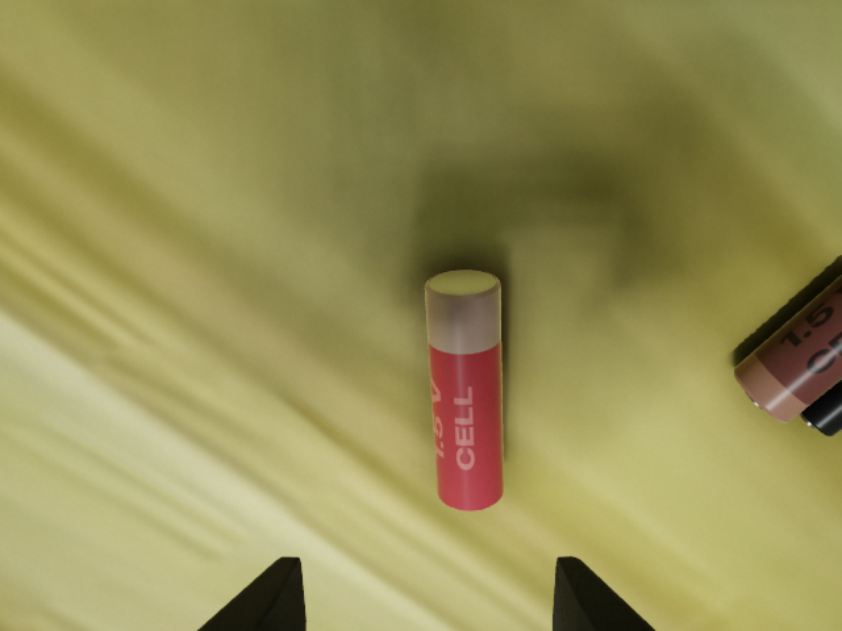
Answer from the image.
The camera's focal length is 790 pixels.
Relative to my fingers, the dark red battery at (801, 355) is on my right.
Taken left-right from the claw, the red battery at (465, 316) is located 6 mm to the right.
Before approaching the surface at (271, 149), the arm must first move 30 mm to the left and 52 mm up.
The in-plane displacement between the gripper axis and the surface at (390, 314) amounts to 8 mm to the left and 18 mm up.
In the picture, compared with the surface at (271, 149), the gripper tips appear lower.
